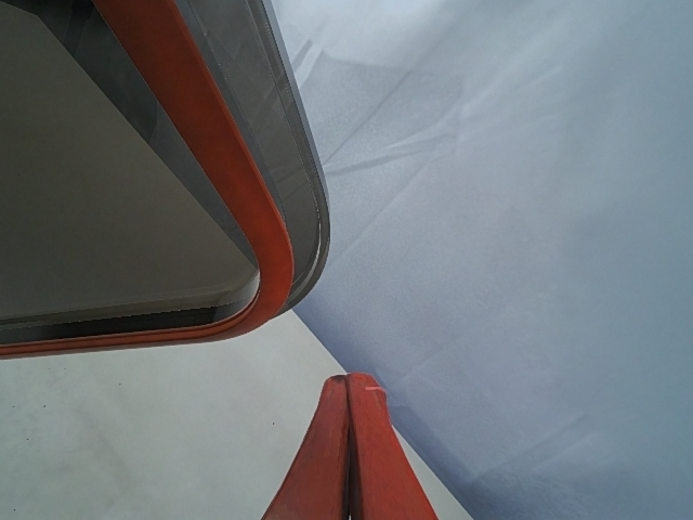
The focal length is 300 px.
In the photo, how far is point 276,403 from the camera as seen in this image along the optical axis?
42.0cm

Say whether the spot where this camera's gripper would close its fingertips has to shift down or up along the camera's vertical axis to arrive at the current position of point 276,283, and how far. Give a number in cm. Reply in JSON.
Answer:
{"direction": "up", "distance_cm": 3.5}

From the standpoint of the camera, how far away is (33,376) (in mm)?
274

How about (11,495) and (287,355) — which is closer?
(11,495)

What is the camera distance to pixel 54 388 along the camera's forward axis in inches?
10.95

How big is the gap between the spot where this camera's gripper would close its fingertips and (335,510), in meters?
0.037

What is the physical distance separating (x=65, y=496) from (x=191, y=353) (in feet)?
0.535

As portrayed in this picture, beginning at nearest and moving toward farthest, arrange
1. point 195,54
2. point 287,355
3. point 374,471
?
point 195,54 < point 374,471 < point 287,355

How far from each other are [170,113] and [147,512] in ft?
1.208

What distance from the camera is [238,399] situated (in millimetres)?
388

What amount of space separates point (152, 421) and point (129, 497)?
63 mm

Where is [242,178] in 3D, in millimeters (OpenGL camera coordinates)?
(-13, 10, -38)

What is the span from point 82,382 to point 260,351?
0.688 ft

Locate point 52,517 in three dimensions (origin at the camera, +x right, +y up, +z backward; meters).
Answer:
(-0.224, -0.196, -0.229)

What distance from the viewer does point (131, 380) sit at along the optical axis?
1.058 ft

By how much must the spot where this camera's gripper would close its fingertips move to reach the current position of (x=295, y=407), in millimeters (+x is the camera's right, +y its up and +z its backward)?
(-75, -174, -351)

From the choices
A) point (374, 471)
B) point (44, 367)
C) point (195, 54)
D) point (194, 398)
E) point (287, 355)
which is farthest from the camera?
point (287, 355)

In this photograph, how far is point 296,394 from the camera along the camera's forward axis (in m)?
0.451

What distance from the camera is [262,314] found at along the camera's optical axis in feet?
0.206

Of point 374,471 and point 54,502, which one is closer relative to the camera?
point 374,471

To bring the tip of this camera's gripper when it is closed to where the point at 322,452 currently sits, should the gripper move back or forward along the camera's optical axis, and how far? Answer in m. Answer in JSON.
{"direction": "back", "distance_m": 0.027}

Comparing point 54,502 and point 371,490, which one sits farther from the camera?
point 54,502

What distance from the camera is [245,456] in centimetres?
34.8

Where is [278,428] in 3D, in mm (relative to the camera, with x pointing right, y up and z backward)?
(-90, -223, -398)

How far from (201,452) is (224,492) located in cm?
4.6

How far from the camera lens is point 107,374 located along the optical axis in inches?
12.29

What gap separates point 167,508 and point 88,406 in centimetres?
12.0
